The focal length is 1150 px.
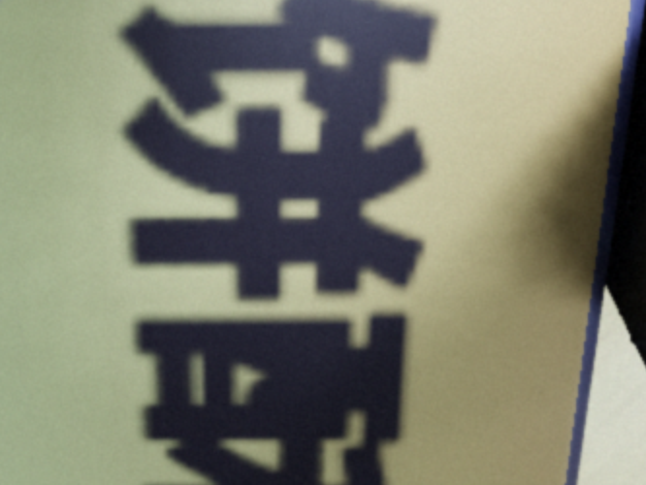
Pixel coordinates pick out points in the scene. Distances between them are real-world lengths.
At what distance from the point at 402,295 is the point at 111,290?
19 mm

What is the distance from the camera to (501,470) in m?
0.084

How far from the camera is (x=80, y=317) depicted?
76mm

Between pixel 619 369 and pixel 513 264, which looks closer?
pixel 513 264

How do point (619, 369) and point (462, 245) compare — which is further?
point (619, 369)

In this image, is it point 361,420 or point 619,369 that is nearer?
point 361,420

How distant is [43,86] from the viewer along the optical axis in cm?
6.9

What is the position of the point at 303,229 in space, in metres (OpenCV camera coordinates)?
(-0.001, -0.001, 0.075)

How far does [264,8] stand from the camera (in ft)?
0.223

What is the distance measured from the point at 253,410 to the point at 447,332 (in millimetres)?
14

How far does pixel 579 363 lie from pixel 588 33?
0.076 ft

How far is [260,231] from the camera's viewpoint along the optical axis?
0.074 metres

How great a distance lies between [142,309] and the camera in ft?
0.251

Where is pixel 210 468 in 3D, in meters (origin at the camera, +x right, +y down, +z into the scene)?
(-0.008, 0.016, 0.082)

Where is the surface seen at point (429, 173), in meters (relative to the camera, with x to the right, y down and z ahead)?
(0.007, -0.004, 0.073)

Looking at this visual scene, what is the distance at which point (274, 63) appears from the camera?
0.228ft

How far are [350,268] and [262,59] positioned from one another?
0.015 meters

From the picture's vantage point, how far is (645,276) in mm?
74

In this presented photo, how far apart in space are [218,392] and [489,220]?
0.072 ft

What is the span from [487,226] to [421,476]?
20 mm

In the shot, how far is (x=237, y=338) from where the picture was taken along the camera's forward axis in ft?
0.255
